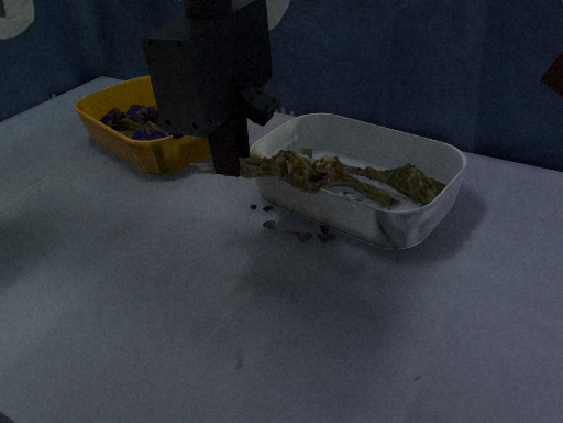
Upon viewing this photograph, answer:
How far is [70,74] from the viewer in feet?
3.287

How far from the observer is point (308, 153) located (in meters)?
0.678

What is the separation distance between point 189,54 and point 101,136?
0.412m

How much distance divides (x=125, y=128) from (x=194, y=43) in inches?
17.77

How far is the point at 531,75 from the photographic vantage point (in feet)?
1.956

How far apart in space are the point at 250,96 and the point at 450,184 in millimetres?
228

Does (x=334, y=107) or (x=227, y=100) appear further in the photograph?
(x=334, y=107)

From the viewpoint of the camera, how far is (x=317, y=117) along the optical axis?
2.247ft

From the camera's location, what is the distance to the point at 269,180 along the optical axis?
0.582m

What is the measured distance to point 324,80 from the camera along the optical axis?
77.2cm

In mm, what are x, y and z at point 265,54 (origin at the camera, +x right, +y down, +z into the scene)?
(-16, -158, 502)

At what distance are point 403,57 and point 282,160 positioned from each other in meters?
0.298

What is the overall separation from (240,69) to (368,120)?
350 mm

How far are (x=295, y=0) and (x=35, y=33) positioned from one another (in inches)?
19.63

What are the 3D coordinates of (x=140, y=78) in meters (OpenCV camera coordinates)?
(-0.242, -0.227, 0.852)

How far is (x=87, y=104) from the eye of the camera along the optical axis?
80.5cm

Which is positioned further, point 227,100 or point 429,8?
point 429,8

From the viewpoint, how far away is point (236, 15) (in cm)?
43.7

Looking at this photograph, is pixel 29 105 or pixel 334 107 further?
pixel 29 105

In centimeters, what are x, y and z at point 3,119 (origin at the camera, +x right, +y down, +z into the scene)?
(-51.1, -16.9, 91.7)

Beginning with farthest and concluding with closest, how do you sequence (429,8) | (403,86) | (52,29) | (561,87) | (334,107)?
(52,29) > (334,107) > (403,86) > (429,8) > (561,87)

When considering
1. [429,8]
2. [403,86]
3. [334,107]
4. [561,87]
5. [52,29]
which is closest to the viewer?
[561,87]

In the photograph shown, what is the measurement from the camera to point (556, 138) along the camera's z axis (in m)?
0.620
